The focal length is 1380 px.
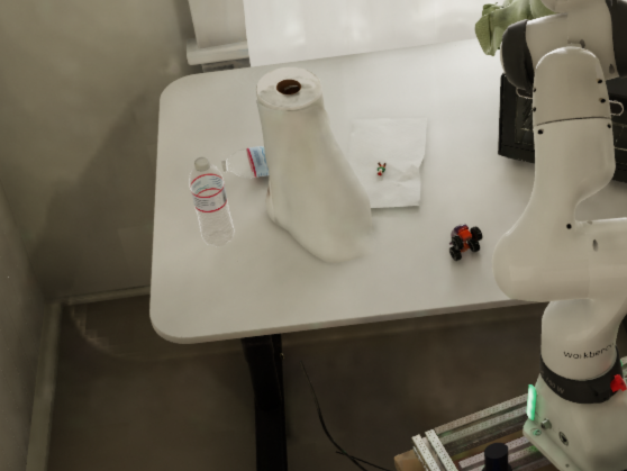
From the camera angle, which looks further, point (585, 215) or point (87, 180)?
point (87, 180)

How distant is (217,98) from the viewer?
297.2cm

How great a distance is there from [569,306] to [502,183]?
2.279 feet

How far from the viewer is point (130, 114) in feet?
10.581

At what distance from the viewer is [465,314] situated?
3438 mm

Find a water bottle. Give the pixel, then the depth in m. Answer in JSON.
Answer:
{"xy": [210, 193], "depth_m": 2.534}

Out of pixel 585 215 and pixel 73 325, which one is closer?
pixel 585 215

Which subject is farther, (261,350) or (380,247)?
(261,350)

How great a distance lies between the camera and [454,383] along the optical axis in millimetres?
3282

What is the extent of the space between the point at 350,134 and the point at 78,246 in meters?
0.983

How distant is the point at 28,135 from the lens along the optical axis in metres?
3.248

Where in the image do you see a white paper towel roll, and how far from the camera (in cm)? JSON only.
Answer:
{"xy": [343, 225], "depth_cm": 256.3}

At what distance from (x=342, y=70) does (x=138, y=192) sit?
0.686 meters

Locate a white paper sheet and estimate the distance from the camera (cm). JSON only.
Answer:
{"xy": [396, 148], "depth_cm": 277.4}

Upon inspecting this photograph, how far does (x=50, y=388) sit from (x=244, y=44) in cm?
100.9

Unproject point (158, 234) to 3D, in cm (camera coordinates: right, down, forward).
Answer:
(-30.1, -0.2, 268.2)

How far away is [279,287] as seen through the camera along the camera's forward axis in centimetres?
254.0

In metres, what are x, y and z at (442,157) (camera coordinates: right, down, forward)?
(0.257, -0.155, 2.746)

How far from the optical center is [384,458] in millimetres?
3149

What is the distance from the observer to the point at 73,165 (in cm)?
332.1
